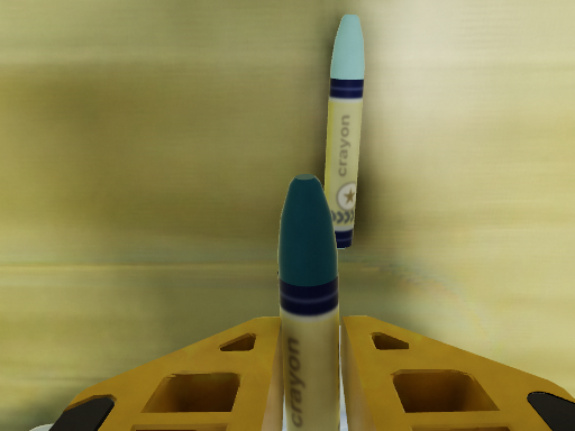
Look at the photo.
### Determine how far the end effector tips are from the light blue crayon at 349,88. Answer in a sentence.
The light blue crayon at 349,88 is located 8.5 cm from the end effector's fingertips.

